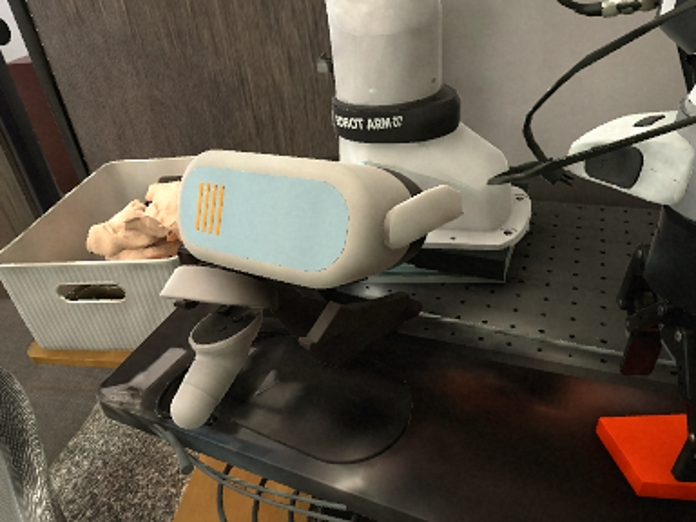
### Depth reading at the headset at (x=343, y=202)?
0.32 meters

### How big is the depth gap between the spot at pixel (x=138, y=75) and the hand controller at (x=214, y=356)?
0.79 meters

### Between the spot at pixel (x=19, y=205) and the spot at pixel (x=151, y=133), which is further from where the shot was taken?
the spot at pixel (x=19, y=205)

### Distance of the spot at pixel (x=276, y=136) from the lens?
1.19 meters

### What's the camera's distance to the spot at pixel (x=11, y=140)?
1.57 meters

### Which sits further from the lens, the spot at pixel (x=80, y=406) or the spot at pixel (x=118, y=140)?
the spot at pixel (x=80, y=406)

